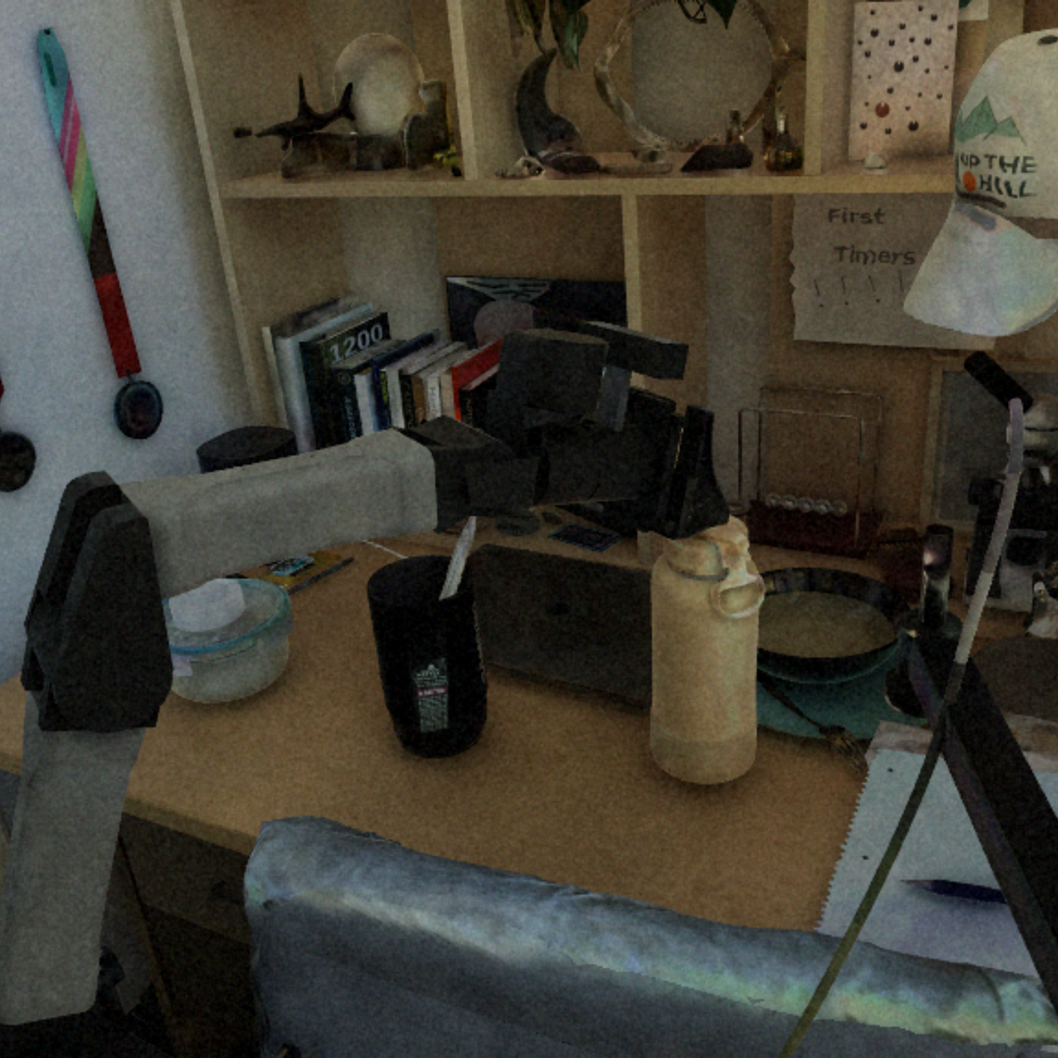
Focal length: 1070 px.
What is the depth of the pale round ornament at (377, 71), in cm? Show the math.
Actual span ≈ 12.1 cm
Edge pixels: (375, 33), (381, 133)
Span in pixels = √((381 - 375)² + (133 - 33)²) = 100 px
Depth = focal length × actual span / span in pixels = 1070 × 12.1 / 100 = 129.5 cm
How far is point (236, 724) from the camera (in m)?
1.136
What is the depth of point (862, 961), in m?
0.593
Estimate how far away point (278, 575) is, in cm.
143.8
